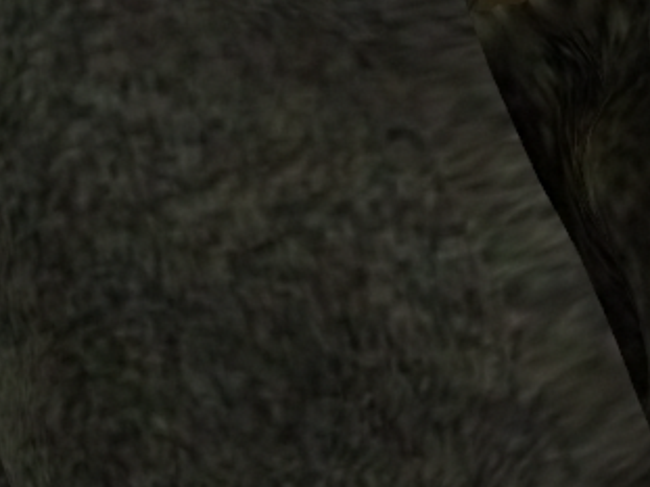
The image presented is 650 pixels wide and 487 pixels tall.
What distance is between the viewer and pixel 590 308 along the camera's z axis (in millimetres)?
171

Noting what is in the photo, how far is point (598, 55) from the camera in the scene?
273 mm

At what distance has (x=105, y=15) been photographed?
6.22 inches

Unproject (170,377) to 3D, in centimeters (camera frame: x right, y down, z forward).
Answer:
(-1.6, 1.4, 15.7)

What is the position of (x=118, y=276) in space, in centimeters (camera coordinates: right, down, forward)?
(-2.1, 0.3, 15.6)

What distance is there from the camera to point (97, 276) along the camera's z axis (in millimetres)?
156

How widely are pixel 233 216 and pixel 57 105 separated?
21 mm

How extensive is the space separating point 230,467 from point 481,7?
0.626 feet

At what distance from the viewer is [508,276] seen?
0.550ft

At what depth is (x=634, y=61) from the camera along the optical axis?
24.5 centimetres

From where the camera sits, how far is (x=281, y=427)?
15.8cm

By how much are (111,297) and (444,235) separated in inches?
1.46

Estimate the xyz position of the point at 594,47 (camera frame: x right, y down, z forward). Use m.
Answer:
(0.047, -0.034, 0.276)

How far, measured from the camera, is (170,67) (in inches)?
6.26

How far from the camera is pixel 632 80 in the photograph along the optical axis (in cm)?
24.4
